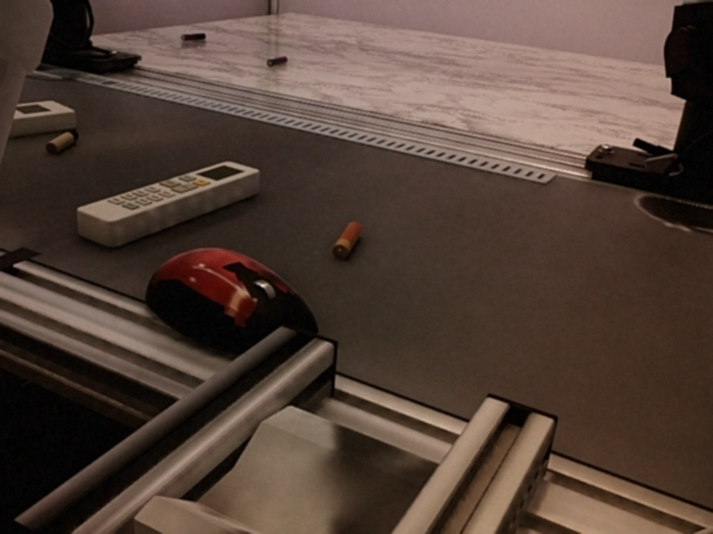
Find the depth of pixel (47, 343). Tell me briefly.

Estimated at 37.7 centimeters.

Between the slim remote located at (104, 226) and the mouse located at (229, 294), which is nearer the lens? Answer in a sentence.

The mouse is in front.

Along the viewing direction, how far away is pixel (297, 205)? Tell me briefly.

About 57.7 centimeters.

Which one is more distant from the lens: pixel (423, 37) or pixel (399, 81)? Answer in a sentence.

Pixel (423, 37) lies farther out.

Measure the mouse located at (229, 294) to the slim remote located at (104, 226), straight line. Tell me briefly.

Looks like 14.0 centimeters.

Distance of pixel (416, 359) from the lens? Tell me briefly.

Estimated at 38.7 centimeters.

